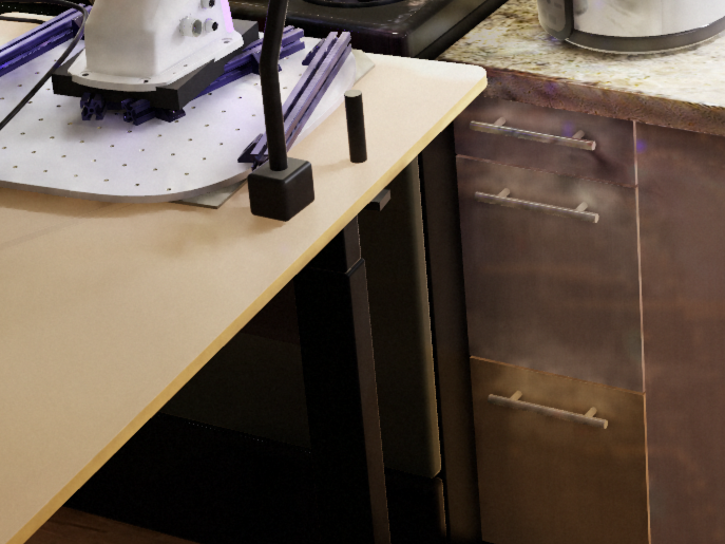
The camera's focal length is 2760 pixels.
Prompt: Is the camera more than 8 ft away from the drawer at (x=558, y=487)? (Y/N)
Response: Y

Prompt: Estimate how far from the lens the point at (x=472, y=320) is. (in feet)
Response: 12.2

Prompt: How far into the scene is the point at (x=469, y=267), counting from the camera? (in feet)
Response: 12.1

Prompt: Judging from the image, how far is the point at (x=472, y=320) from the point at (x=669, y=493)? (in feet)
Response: 1.1

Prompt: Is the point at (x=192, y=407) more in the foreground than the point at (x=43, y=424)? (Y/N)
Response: N

